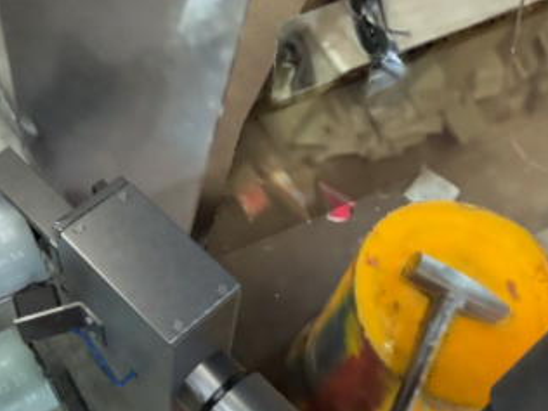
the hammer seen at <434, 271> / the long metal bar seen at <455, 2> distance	0.37 m.
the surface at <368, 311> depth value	0.89 m.
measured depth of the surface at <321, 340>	1.08 m.
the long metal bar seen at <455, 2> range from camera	1.04 m.
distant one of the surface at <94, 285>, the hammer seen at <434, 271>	The hammer seen at <434, 271>.
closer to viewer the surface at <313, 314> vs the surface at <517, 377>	The surface at <517, 377>.
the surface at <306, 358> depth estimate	1.21 m.
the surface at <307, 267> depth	1.30 m.
